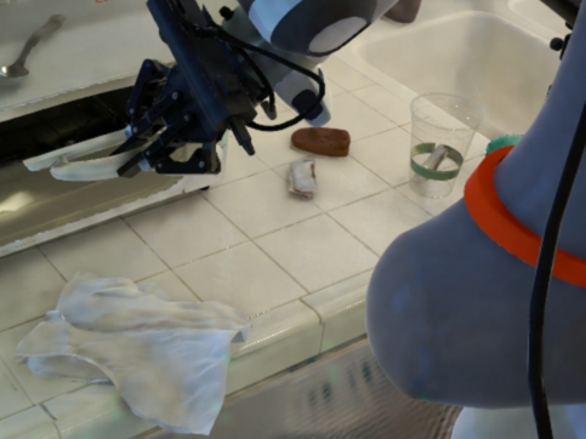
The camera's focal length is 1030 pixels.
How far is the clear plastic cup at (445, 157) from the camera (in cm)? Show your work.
Real size ≈ 13.0 cm
Endpoints: (444, 197), (447, 93)
Size in pixels = sqrt((447 - 444)^2 + (197 - 93)^2) = 104 px
Distance = focal length * real size / size in pixels = 1030 * 13.0 / 104 = 128.8 cm
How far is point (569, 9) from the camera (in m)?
1.081
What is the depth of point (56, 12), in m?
1.204
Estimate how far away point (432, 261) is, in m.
0.543
